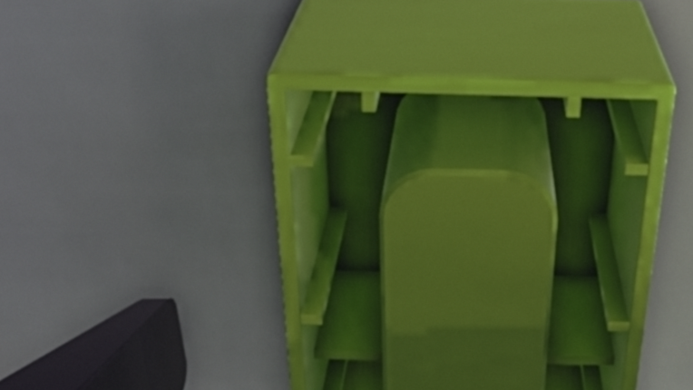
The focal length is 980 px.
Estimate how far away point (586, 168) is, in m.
0.099
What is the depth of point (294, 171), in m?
0.081
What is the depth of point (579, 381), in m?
0.112
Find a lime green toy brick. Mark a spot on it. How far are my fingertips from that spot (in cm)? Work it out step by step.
Where the fingertips would meet: at (452, 333), depth ≈ 9.5 cm
Lime green toy brick: at (522, 333), depth ≈ 8.7 cm
Ahead = object depth - fingertip depth = 8.7 - 9.5 = -0.8 cm
Right of the fingertips ≈ 0.6 cm
Down from the fingertips ≈ -0.2 cm
Total distance = √(ahead² + right² + down²) = √((-0.8)² + 0.6² + (-0.2)²) = 1.0 cm
